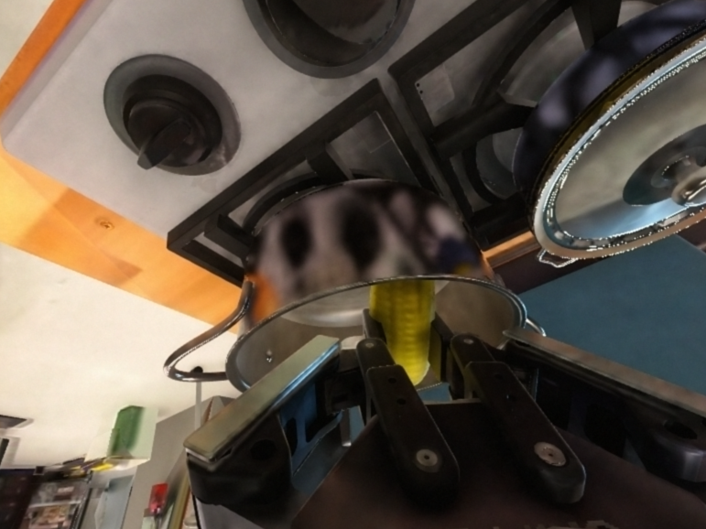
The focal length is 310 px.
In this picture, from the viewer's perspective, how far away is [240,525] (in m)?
0.069

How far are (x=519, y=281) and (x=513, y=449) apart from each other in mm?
207

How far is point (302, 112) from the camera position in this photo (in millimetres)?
132

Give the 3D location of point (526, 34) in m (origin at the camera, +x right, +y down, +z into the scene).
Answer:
(0.063, -0.084, 0.113)

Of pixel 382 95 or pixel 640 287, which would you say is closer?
pixel 382 95

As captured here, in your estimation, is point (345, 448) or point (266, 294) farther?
point (345, 448)

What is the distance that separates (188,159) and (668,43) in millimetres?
159

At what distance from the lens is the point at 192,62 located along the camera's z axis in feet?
0.365

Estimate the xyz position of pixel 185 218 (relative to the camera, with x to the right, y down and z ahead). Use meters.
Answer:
(-0.092, -0.026, 0.166)

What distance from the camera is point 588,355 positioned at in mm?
103

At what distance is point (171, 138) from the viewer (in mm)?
111

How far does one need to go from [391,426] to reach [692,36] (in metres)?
0.132

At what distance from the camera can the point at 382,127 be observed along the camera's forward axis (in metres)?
0.143

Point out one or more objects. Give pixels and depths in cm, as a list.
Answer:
- steel pot lid (597,203): 12.5 cm
- stove knob (169,124): 11.0 cm

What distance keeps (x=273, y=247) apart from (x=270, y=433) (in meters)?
0.067

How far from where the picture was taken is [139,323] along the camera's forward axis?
1.240 m

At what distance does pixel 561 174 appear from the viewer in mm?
110

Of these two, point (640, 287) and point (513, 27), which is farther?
point (640, 287)
